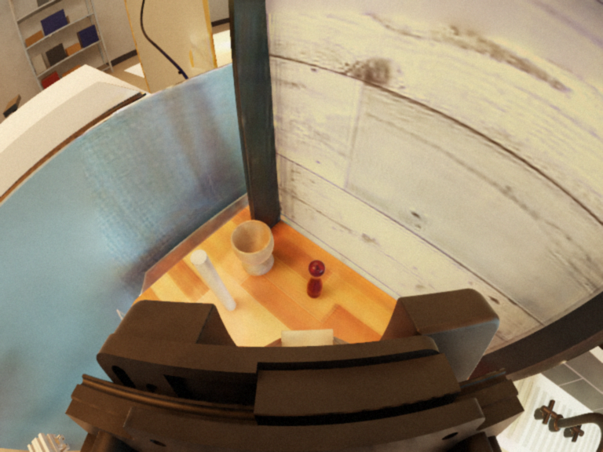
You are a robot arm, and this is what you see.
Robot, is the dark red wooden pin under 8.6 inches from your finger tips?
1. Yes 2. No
1. Yes
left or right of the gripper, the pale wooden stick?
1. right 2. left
2. left
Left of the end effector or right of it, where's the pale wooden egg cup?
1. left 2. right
1. left
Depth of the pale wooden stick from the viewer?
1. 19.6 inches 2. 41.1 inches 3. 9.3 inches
3. 9.3 inches
